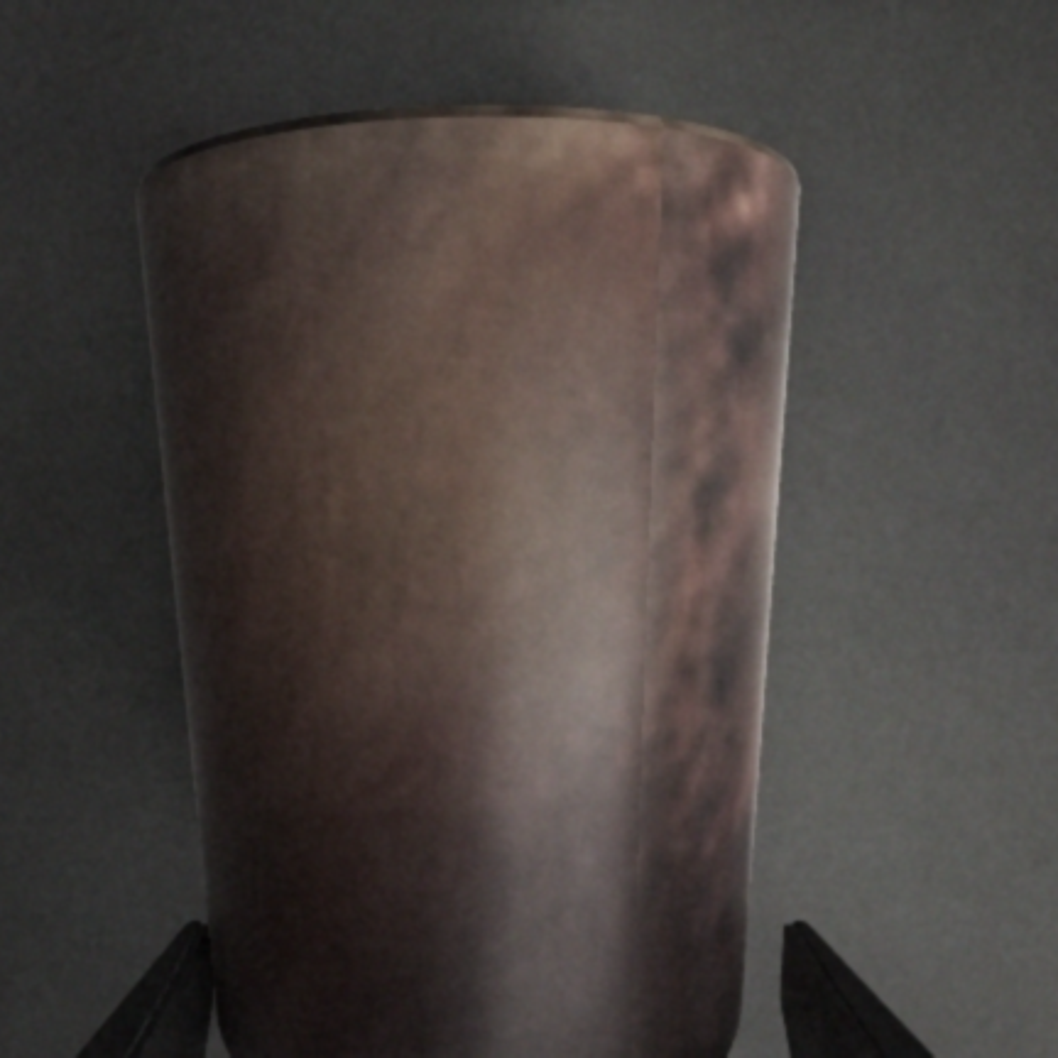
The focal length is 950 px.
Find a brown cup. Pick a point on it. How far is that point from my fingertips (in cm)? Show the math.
Where the fingertips would meet: at (496, 962), depth ~ 12.4 cm
Brown cup: at (498, 579), depth ~ 8.9 cm
Ahead = object depth - fingertip depth = 8.9 - 12.4 = -3.5 cm
Right of the fingertips ~ -0.1 cm
Down from the fingertips ~ -5.2 cm
Distance = sqrt(ahead**2 + right**2 + down**2) = sqrt((-3.5)**2 + (-0.1)**2 + (-5.2)**2) = 6.3 cm
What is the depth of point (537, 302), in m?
0.085
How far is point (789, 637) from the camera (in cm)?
16.8
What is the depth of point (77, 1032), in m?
0.170
